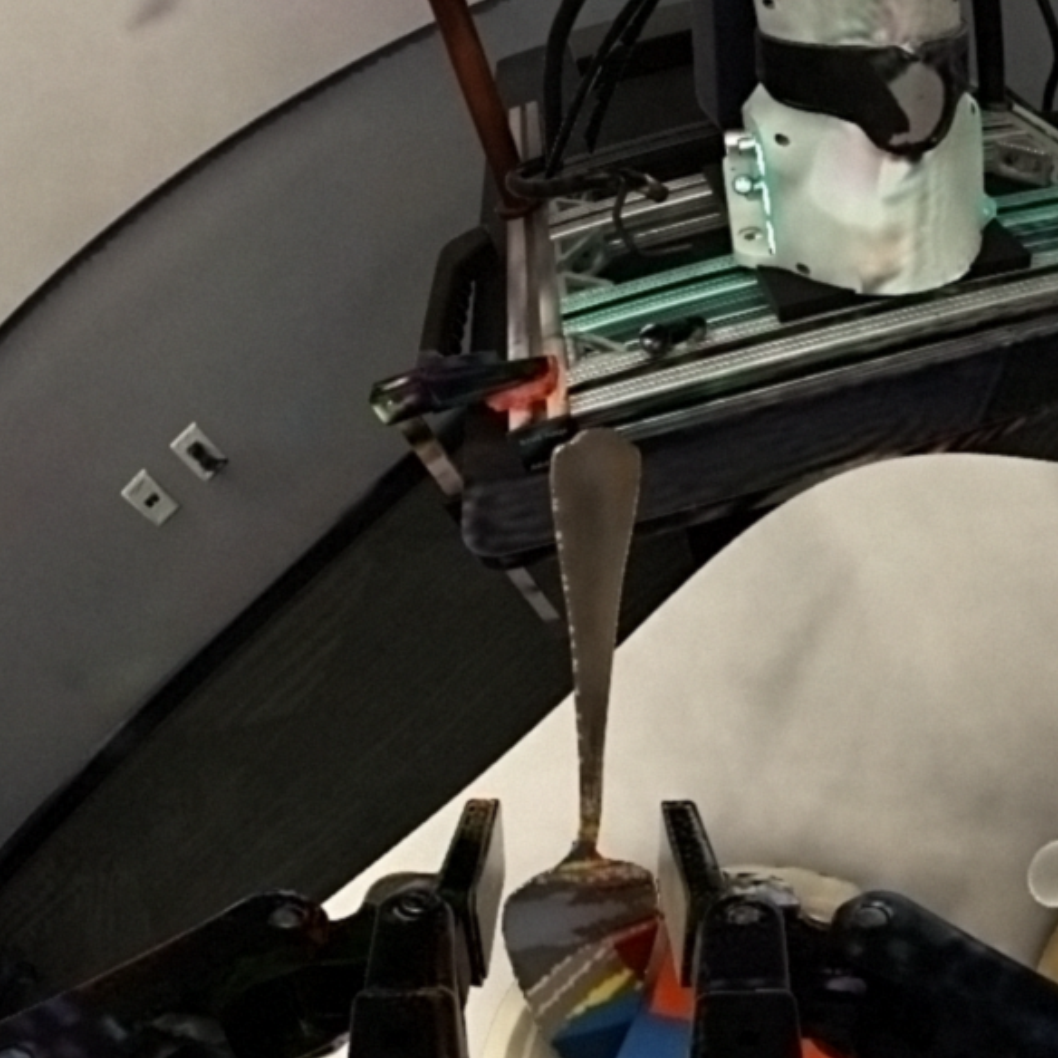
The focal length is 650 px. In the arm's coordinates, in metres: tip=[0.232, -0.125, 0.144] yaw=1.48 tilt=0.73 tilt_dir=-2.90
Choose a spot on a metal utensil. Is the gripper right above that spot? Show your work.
Metal utensil: at (584, 921)
Spot straight below the gripper: (677, 878)
Gap right in the picture ≈ -0.016 m
Gap up in the picture ≈ -0.018 m
Picture right, in the arm's axes = (cos(yaw), sin(yaw)) = (cos(1.48), sin(1.48)) = (0.091, 0.996)
Picture up, in the arm's axes = (-sin(yaw), cos(yaw)) = (-0.996, 0.091)
Move = gap right × picture right + gap up × picture up = -0.016 × (0.091, 0.996) + (-0.018) × (-0.996, 0.091) = (0.016, -0.018) m
Target = tip + move = (0.232, -0.125) + (0.016, -0.018) = (0.248, -0.143) m
Length of the move = √(0.016² + (-0.018)²) = 0.024 m
Lined up (within 0.02 m)? 0.024 ≥ 0.02, so no
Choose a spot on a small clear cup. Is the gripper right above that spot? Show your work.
Small clear cup: at (1055, 886)
Spot straight below the gripper: (677, 878)
Gap right in the picture ≈ 0.142 m
Gap up in the picture ≈ -0.032 m
Picture right, in the arm's axes = (cos(yaw), sin(yaw)) = (cos(1.48), sin(1.48)) = (0.091, 0.996)
Picture up, in the arm's axes = (-sin(yaw), cos(yaw)) = (-0.996, 0.091)
Move = gap right × picture right + gap up × picture up = 0.142 × (0.091, 0.996) + (-0.032) × (-0.996, 0.091) = (0.045, 0.139) m
Target = tip + move = (0.232, -0.125) + (0.045, 0.139) = (0.277, 0.014) m
Length of the move = √(0.045² + 0.139²) = 0.146 m
Lined up (within 0.02 m)? 0.146 ≥ 0.02, so no
